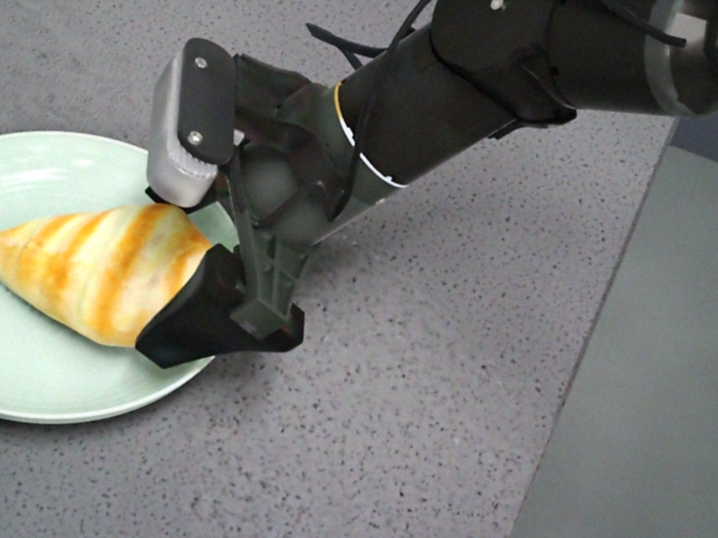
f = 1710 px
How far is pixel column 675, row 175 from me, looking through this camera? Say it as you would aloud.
Two hundred twenty-eight centimetres
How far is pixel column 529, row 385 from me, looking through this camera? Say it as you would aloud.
Eighty-eight centimetres
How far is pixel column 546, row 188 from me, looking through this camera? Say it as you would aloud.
Ninety-nine centimetres
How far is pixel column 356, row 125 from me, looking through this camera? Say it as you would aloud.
Seventy-five centimetres
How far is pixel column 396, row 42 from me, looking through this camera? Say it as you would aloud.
Seventy-one centimetres
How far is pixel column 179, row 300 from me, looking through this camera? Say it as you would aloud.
Seventy-eight centimetres
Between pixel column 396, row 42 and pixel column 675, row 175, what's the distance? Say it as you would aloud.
One hundred sixty-three centimetres
